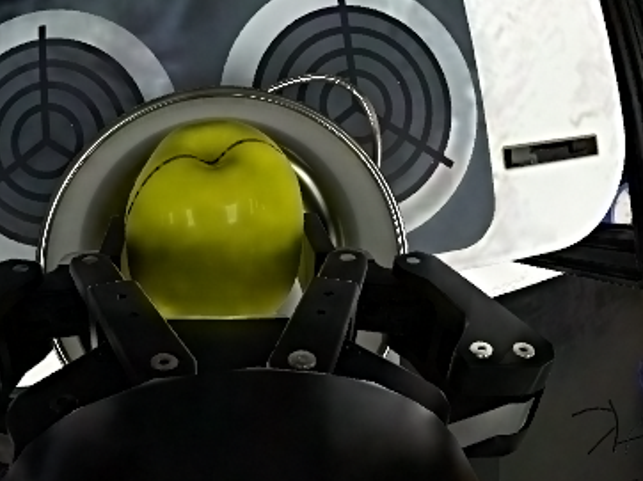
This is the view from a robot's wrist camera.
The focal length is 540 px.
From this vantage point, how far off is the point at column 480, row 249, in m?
0.246 m
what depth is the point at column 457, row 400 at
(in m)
0.112 m
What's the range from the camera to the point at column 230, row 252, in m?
0.149 m
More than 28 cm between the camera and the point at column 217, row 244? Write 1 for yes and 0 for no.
0
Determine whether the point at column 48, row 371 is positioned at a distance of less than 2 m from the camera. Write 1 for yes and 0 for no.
1
